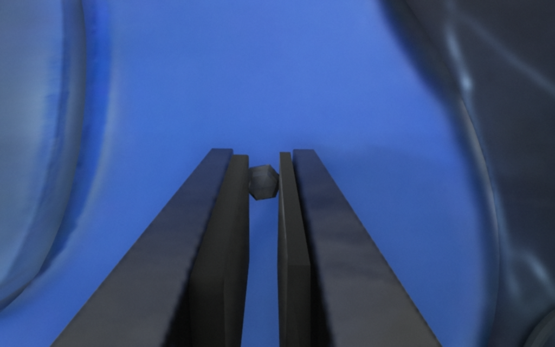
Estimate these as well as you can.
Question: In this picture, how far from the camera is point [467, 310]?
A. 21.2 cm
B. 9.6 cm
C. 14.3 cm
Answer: B

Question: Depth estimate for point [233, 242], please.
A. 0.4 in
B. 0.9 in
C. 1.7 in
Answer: C

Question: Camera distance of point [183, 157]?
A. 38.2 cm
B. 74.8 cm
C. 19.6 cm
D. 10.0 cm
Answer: D

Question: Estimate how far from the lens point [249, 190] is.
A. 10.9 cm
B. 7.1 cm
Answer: B

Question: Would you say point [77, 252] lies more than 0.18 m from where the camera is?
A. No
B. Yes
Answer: A

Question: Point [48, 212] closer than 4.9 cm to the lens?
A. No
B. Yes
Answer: A

